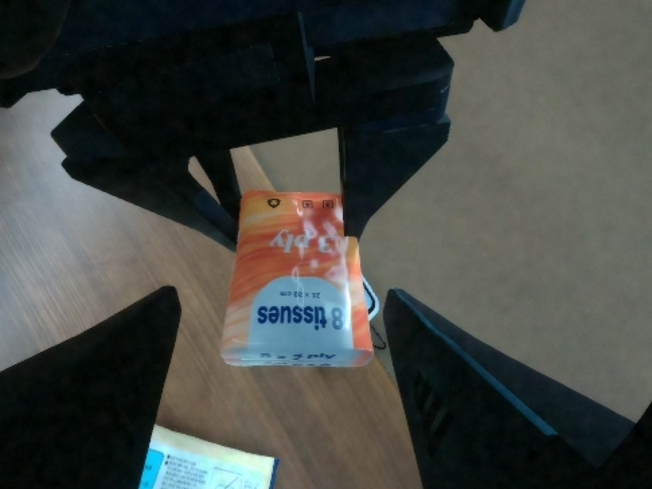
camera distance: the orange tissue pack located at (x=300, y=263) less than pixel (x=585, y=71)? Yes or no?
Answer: Yes.
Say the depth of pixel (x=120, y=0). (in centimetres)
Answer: Around 3.7cm.
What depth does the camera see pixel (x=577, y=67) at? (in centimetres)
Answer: Around 30.1cm.
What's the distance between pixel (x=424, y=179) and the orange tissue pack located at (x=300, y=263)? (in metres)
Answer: Around 0.340m.
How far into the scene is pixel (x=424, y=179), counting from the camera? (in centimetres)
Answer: Around 40.1cm.
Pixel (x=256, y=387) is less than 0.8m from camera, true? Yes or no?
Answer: Yes.
